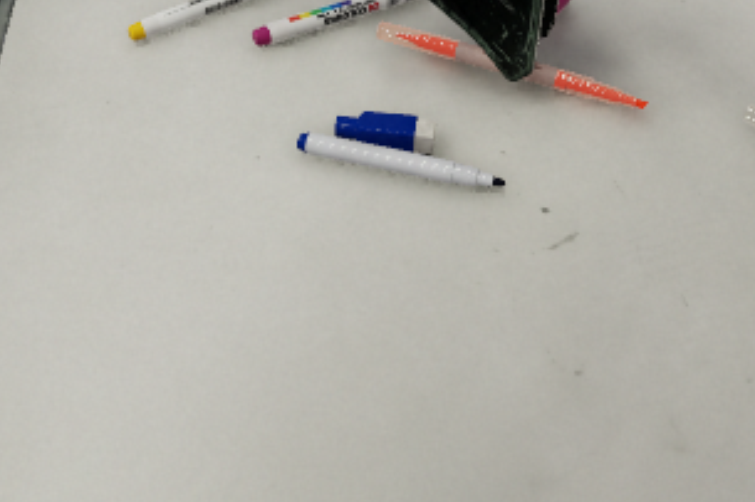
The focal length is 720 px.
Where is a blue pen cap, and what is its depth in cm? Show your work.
Position in the image: (409, 139)
Endpoints: (336, 118), (435, 138)
Size in the image = √((435 - 336)² + (138 - 118)²) = 101 px
Physical size ≈ 4.1 cm
Distance = focal length × physical size / size in the image = 720 × 4.1 / 101 = 29.2 cm
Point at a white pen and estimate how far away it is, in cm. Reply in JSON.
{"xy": [332, 16], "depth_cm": 36.4}
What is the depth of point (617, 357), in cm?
21.8
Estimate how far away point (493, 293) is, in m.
0.242
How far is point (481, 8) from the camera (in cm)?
28.7
